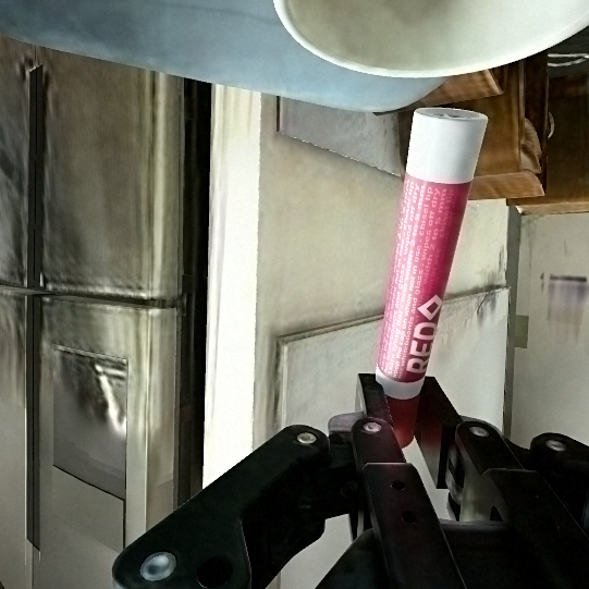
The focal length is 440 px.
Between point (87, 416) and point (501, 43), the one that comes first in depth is point (501, 43).
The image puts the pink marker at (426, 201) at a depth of 11.4 cm.
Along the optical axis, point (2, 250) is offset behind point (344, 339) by 26.9 cm.
